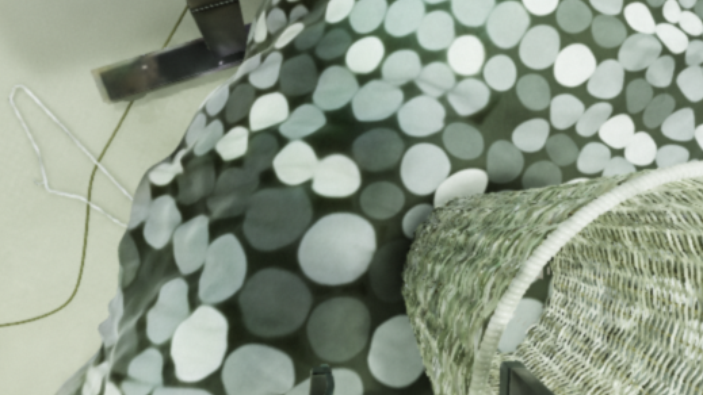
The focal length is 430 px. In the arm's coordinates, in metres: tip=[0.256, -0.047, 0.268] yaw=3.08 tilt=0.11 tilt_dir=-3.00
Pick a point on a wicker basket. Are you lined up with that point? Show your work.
Wicker basket: at (473, 236)
Going straight down, the gripper lands at: (328, 255)
Offset right in the picture ≈ 0.087 m
Offset up in the picture ≈ 0.038 m
Picture right, in the arm's axes = (cos(yaw), sin(yaw)) = (cos(3.08), sin(3.08)) = (-0.998, 0.062)
Picture up, in the arm's axes = (-sin(yaw), cos(yaw)) = (-0.062, -0.998)
Move = offset right × picture right + offset up × picture up = 0.087 × (-0.998, 0.062) + 0.038 × (-0.062, -0.998) = (-0.089, -0.033) m
Goal = tip + move = (0.256, -0.047) + (-0.089, -0.033) = (0.167, -0.080) m
Length of the move = √((-0.089)² + (-0.033)²) = 0.095 m
Lined up (within 0.02 m)? 0.095 ≥ 0.02, so no
